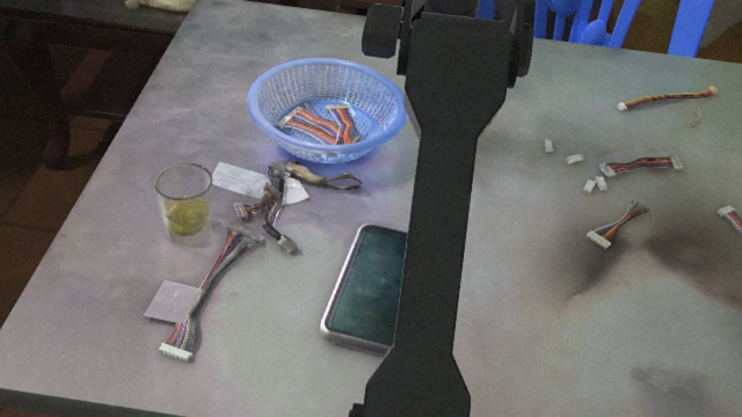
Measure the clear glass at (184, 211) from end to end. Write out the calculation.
Actual size ≈ 8.4 cm
Endpoints: (184, 162), (184, 245)
Size in the image = 245 − 162 = 83 px
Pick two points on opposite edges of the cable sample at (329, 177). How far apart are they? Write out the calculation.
Actual size ≈ 8.5 cm
Endpoints: (286, 168), (360, 185)
Size in the image = √((360 − 286)² + (185 − 168)²) = 76 px
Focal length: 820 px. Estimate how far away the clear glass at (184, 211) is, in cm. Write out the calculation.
Distance = focal length × actual size ÷ size in the image = 820 × 8.4 ÷ 83 = 83.0 cm
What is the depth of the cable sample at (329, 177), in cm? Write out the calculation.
Distance = focal length × actual size ÷ size in the image = 820 × 8.5 ÷ 76 = 91.7 cm
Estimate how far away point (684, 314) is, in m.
0.82
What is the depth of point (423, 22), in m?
0.56
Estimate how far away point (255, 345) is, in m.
0.75
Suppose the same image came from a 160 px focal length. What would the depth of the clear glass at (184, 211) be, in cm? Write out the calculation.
Distance = focal length × actual size ÷ size in the image = 160 × 8.4 ÷ 83 = 16.2 cm
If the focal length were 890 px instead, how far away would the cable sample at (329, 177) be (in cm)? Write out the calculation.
Distance = focal length × actual size ÷ size in the image = 890 × 8.5 ÷ 76 = 99.5 cm
